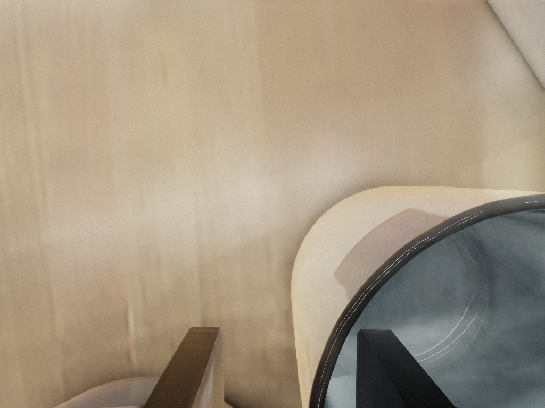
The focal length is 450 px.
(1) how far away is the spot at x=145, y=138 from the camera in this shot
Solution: 15.8 centimeters.
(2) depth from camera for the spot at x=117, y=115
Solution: 15.8 centimeters.
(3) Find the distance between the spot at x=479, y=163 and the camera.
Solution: 16.0 centimeters.
